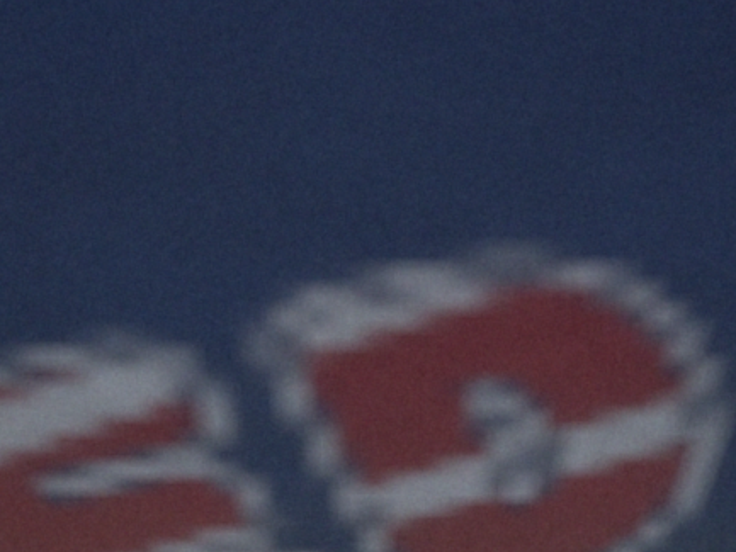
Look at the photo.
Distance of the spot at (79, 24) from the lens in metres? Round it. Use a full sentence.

The distance from the camera to the spot at (79, 24) is 0.06 m.

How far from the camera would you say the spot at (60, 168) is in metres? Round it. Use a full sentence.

The spot at (60, 168) is at a depth of 0.07 m.

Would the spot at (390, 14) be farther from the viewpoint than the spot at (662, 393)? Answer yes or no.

no

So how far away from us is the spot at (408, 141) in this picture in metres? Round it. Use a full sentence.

The depth of the spot at (408, 141) is 0.07 m.

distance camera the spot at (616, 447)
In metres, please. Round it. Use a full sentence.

Looking through the camera, the spot at (616, 447) is about 0.09 m away.

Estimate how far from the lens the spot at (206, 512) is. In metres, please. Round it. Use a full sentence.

Seen from the camera, the spot at (206, 512) lies at a depth of 0.09 m.

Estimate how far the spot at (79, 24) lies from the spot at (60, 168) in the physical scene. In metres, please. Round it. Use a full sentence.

Measured in 3D, the distance from the spot at (60, 168) to the spot at (79, 24) is 0.01 m.

